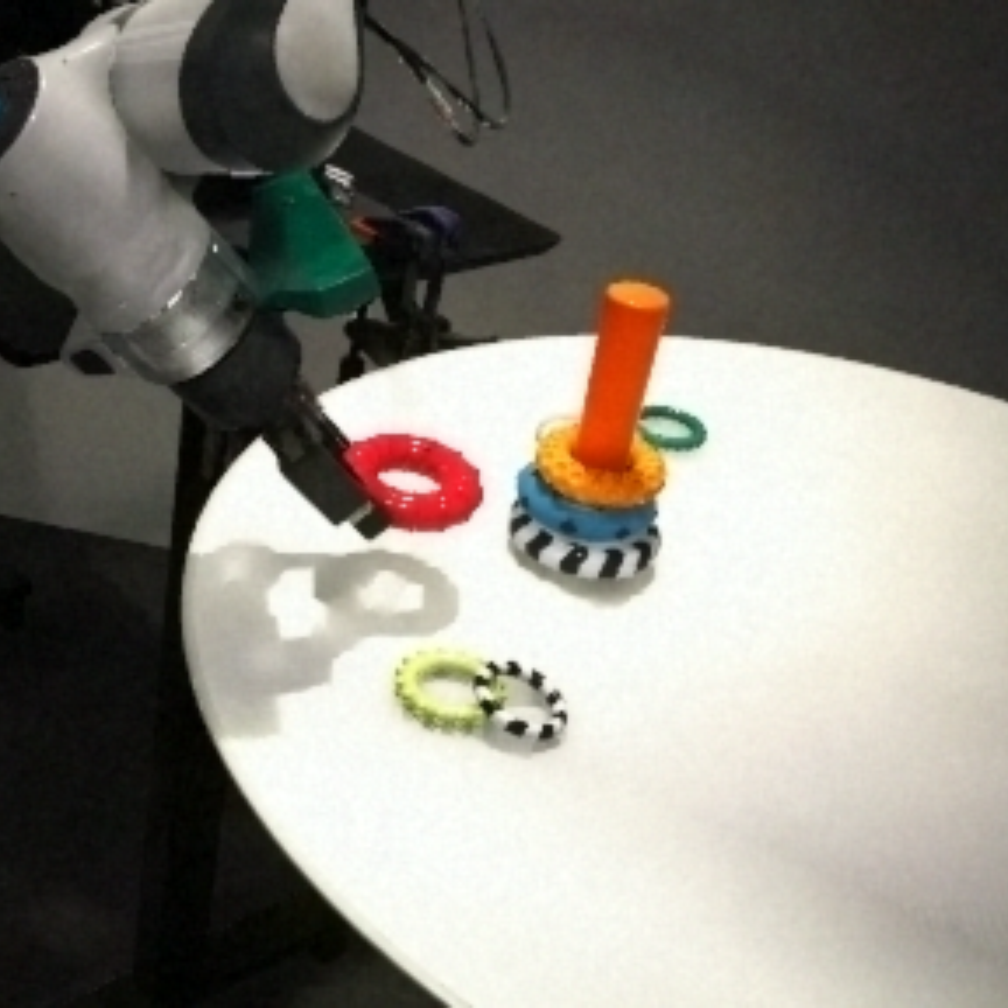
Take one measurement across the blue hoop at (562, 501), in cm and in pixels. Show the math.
Actual span ≈ 9.0 cm
Opposite edges: (515, 487), (645, 528)
Span in the image = √((645 - 515)² + (528 - 487)²) = 136 px
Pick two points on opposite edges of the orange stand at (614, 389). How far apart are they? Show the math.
Actual span ≈ 12.5 cm
Opposite edges: (595, 468), (641, 283)
Span in the image = √((641 - 595)² + (468 - 283)²) = 191 px
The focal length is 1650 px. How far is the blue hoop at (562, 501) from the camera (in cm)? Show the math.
Distance from the camera = focal length · actual span / span in the image = 1650 · 9.0 / 136 = 109.2 cm
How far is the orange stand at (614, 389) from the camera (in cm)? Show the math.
Distance from the camera = focal length · actual span / span in the image = 1650 · 12.5 / 191 = 108.0 cm
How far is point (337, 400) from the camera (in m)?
1.30
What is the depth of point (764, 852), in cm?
90.0
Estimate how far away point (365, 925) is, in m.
0.82
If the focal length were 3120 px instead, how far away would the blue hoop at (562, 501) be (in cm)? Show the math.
Distance from the camera = focal length · actual span / span in the image = 3120 · 9.0 / 136 = 206.5 cm
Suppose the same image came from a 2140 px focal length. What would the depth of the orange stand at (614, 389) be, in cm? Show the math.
Distance from the camera = focal length · actual span / span in the image = 2140 · 12.5 / 191 = 140.1 cm
